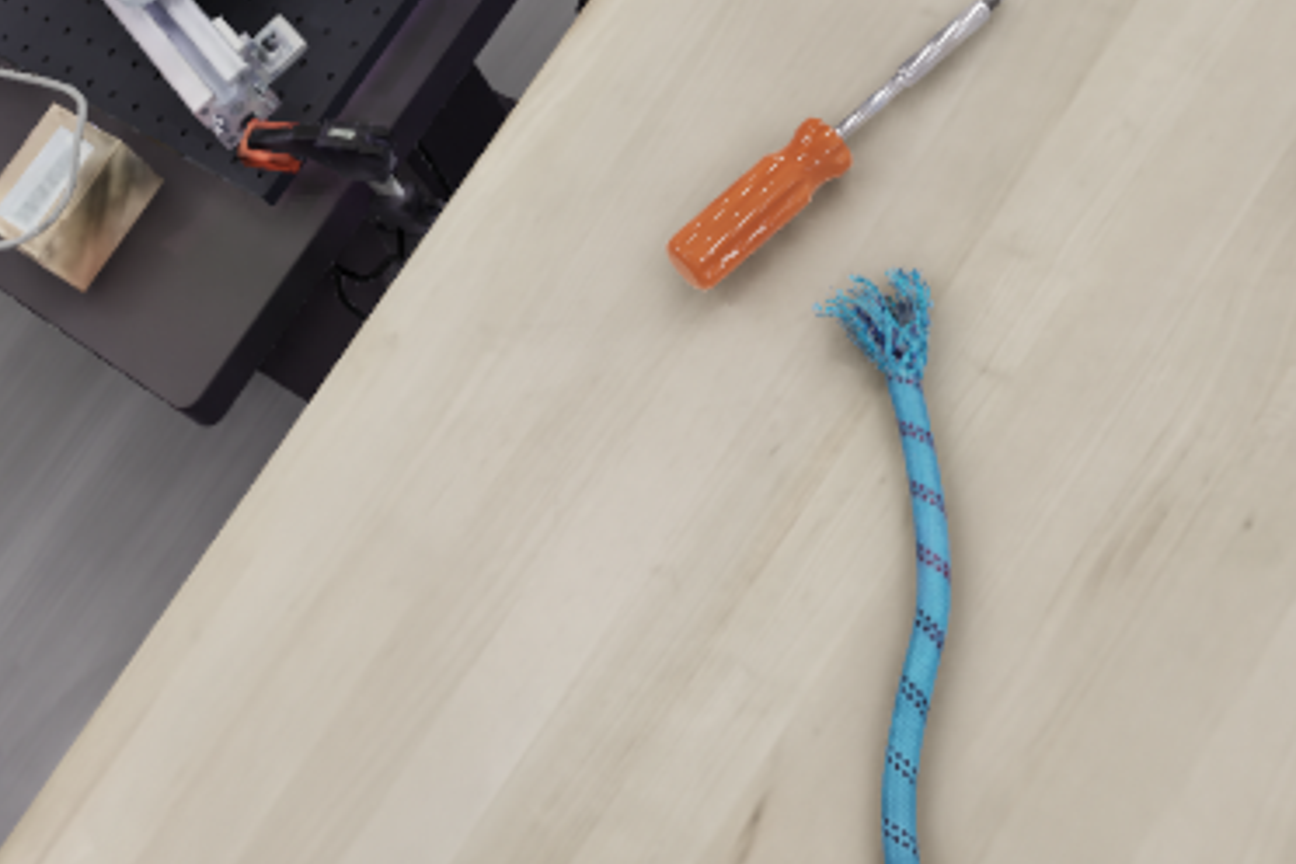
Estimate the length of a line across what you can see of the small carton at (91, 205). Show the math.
Real span ≈ 9.3 cm
Endpoints: (49, 271), (128, 147)
Apparent span = √((128 − 49)² + (271 − 147)²) = 147 px
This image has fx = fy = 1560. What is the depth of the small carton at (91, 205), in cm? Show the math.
Distance = focal length × real span ÷ apparent span = 1560 × 9.3 ÷ 147 = 98.7 cm
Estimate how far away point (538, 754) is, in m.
0.646
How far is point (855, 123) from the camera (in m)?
0.673
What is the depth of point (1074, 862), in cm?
55.3
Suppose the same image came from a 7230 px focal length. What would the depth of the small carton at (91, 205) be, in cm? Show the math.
Distance = focal length × real span ÷ apparent span = 7230 × 9.3 ÷ 147 = 457.4 cm
